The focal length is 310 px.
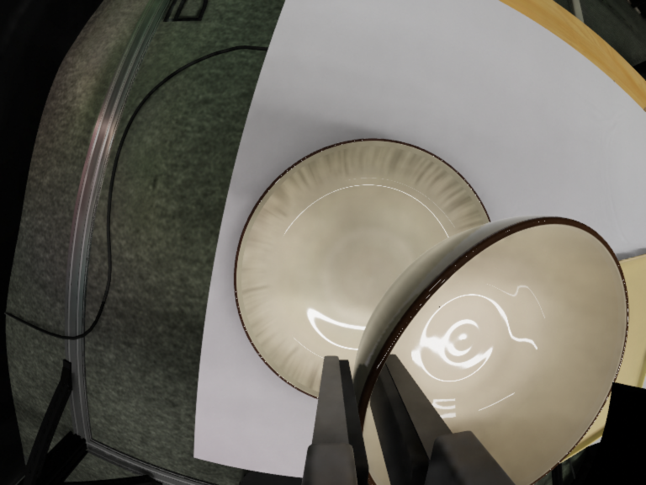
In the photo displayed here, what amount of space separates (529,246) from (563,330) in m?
0.051

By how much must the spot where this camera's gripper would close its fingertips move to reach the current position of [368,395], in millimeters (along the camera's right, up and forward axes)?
(0, 6, -20)

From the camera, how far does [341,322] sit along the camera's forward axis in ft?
0.708

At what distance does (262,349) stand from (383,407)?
0.136m

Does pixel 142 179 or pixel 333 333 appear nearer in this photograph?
pixel 333 333

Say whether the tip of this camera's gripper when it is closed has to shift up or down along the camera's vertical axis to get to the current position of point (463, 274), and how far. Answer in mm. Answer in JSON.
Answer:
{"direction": "up", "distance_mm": 31}

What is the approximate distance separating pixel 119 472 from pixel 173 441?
0.385m

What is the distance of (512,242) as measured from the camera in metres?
0.107

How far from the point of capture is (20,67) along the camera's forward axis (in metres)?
0.529

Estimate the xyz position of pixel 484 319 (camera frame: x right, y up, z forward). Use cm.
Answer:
(7.4, -3.6, 12.8)

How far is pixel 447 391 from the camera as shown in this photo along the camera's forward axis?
130 mm

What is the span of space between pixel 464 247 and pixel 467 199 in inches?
5.62

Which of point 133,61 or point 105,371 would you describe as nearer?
point 133,61

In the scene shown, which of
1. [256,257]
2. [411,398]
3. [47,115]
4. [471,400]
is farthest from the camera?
[47,115]

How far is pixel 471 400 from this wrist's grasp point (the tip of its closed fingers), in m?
0.080

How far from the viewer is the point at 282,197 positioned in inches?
7.57

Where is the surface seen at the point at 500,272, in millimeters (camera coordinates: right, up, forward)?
(78, -13, 121)

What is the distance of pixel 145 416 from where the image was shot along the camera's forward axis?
809mm

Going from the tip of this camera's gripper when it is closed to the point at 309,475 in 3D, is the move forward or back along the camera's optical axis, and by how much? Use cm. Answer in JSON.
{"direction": "back", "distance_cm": 5.6}

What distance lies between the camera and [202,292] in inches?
31.80

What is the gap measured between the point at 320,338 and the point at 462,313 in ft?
0.378

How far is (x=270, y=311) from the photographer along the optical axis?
20.6 centimetres

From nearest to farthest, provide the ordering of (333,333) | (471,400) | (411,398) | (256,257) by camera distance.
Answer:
(411,398) < (471,400) < (256,257) < (333,333)

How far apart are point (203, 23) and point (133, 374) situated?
1123mm

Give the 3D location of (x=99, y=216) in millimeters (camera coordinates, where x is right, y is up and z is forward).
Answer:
(-667, 77, 766)

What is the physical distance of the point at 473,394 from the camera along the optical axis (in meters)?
0.129

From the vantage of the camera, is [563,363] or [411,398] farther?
[563,363]
